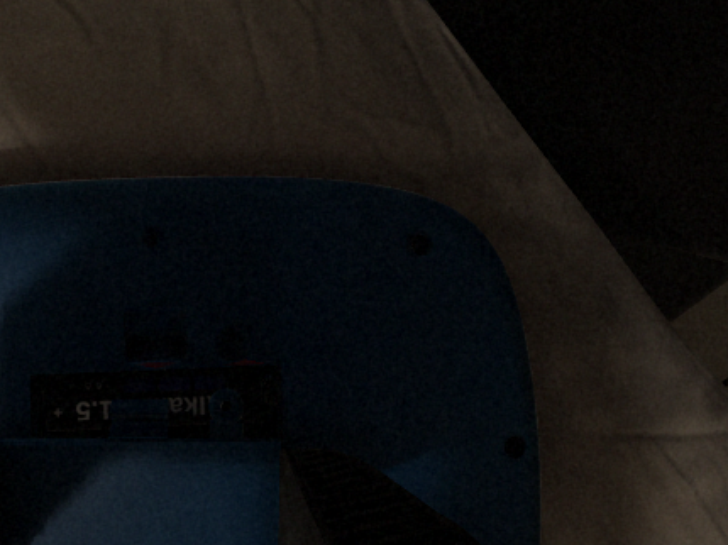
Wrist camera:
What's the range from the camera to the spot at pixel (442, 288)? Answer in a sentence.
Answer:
It's roughly 18.2 centimetres from the lens.
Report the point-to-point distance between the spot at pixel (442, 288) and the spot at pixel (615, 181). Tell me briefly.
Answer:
Looks like 27.0 centimetres.
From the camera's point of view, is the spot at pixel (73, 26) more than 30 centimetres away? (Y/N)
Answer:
N
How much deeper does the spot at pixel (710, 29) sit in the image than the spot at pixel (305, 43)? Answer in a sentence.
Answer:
The spot at pixel (710, 29) is 7.4 centimetres farther back.
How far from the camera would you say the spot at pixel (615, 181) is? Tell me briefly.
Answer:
42.2 centimetres from the camera.
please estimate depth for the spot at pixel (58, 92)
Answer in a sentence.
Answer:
That's 17.8 centimetres.
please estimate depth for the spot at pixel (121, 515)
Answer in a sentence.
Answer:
The camera is 14.7 centimetres from the spot at pixel (121, 515).
